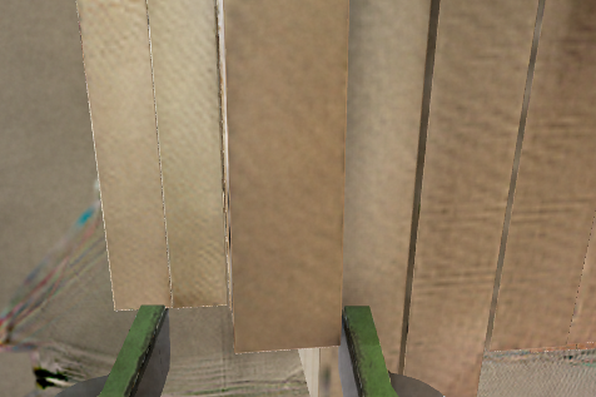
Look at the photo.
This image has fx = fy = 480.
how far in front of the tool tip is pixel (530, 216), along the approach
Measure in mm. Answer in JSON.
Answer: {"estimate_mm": 16}
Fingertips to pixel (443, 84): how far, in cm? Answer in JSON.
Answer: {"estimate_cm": 9.1}
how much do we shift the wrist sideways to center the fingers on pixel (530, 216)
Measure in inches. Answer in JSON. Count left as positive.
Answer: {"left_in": -3.4}
